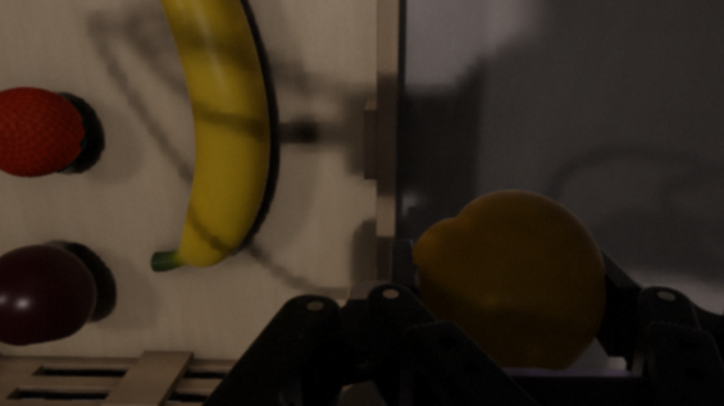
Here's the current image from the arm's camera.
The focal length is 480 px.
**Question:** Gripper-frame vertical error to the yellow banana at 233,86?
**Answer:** up by 0.055 metres

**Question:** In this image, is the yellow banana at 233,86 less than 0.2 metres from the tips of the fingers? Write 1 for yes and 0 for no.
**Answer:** 1

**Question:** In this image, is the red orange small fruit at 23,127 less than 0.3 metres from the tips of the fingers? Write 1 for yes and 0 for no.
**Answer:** 1

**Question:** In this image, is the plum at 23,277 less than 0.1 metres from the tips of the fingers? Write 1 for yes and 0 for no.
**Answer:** 0

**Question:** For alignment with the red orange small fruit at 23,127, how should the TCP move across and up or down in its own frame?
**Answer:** left by 0.199 metres, up by 0.037 metres

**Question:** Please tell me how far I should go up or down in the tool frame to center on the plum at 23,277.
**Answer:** down by 0.036 metres

